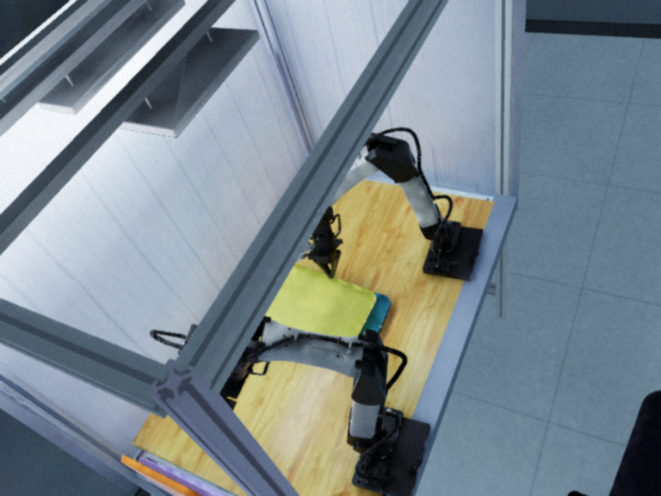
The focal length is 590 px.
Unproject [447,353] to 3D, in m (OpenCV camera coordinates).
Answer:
(0.303, 0.274, 1.532)

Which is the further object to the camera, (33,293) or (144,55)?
(144,55)

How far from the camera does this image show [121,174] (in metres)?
1.382

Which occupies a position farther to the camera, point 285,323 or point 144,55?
point 285,323

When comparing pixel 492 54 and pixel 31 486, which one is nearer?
pixel 492 54

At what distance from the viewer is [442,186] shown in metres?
1.981

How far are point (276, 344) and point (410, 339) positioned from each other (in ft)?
2.133

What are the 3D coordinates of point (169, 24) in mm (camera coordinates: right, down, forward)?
(-391, -541, 1427)

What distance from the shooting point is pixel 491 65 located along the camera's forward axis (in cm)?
154.9

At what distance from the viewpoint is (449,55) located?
1578 mm

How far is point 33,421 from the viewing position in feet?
4.242

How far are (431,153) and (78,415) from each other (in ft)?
4.117

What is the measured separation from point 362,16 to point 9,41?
2.892 ft

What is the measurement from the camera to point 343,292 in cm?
166.1

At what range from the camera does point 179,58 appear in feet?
3.076

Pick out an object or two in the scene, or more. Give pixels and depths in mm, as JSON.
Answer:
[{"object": "orange plastic tray", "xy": [185, 491], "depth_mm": 1188}]

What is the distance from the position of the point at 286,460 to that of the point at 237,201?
2.514 feet

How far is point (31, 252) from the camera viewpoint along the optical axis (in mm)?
1212
